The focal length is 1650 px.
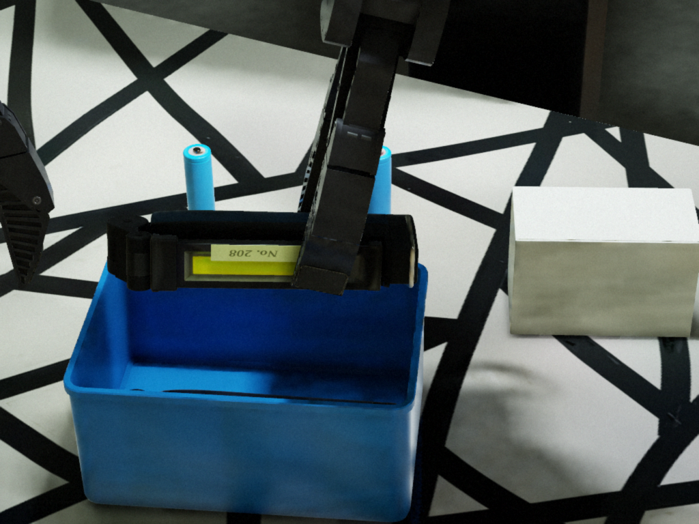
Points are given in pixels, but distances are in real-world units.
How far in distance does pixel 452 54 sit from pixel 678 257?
0.441 metres

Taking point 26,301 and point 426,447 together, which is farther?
point 26,301

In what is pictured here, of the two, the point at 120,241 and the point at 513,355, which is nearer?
the point at 120,241

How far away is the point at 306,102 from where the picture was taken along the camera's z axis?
49.57 inches

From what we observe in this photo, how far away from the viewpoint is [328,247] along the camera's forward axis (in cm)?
81.9

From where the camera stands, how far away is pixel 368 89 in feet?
2.622

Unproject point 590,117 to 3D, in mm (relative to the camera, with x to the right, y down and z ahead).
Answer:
(218, -131, 1491)

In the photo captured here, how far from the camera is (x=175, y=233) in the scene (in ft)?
2.830

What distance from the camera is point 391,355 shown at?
3.242 feet

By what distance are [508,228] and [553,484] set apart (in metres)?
0.247

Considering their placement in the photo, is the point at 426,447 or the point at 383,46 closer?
the point at 383,46

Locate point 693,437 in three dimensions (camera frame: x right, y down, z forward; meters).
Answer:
(0.199, 0.101, 0.952)

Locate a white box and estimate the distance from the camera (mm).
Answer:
(625, 258), 990 mm

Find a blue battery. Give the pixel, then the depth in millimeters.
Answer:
(197,194), 1091 millimeters

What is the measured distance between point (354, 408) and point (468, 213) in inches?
12.54

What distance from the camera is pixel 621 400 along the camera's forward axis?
0.979m

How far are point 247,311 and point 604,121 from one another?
165.0cm

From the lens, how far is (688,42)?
273.9cm

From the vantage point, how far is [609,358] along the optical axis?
3.313ft
